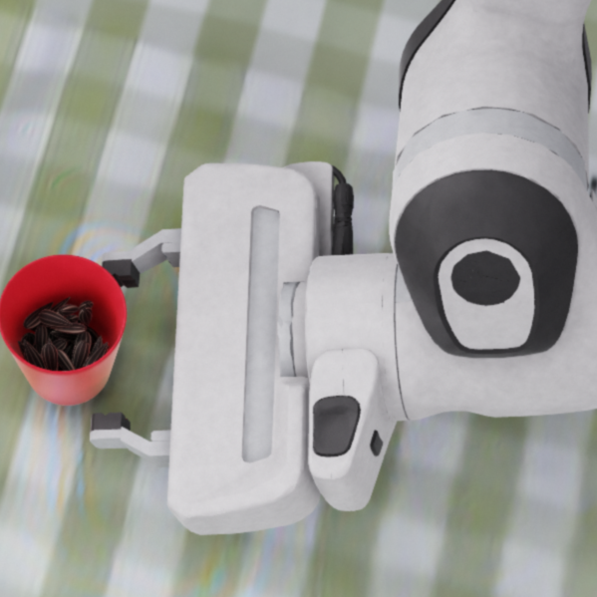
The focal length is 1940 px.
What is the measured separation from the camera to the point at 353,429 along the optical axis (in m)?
0.969

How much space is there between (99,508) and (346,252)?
19.5cm

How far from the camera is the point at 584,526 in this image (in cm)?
107.4

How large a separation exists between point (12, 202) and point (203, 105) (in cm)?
12.8

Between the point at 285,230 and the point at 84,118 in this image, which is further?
the point at 84,118

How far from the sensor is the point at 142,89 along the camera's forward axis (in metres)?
1.155

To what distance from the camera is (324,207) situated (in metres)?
1.050

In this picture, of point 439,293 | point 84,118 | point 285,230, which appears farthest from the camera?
point 84,118

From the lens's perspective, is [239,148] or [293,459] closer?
[293,459]

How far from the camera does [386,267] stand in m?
0.994

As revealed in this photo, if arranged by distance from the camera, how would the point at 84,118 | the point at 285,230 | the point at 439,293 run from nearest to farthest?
1. the point at 439,293
2. the point at 285,230
3. the point at 84,118

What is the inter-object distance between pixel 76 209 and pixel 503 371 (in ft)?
0.957

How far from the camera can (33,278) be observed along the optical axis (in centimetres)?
103.3

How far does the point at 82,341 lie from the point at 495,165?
26.6 cm

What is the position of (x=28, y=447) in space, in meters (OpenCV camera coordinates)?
(-0.149, 0.082, 1.068)

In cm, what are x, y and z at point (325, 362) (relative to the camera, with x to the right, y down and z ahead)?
(1.4, 3.2, 97.8)

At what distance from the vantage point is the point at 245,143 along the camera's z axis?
3.766ft

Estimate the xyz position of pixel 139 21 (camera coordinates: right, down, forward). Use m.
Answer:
(-0.096, -0.167, 1.173)

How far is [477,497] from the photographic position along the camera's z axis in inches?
42.35

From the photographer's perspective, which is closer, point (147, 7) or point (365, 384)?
point (365, 384)

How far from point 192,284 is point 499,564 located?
228 millimetres

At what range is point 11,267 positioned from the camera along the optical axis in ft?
3.633

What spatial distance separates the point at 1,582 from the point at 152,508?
0.297ft
